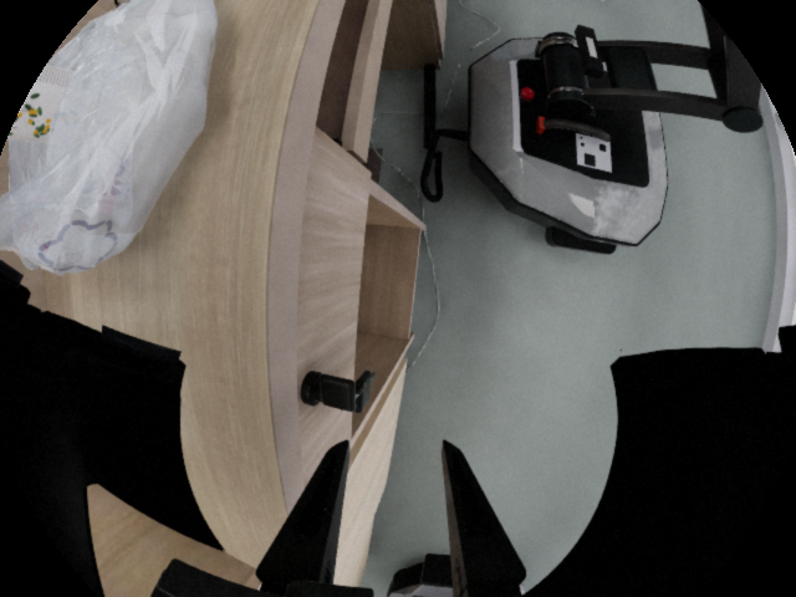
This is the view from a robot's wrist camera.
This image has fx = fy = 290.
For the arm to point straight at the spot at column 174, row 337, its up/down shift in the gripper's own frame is 0.046 m up.
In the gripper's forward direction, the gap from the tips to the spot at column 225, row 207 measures 0.009 m.
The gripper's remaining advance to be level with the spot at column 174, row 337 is 0.011 m.
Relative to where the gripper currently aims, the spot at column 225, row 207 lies 0.066 m left and 0.104 m up.
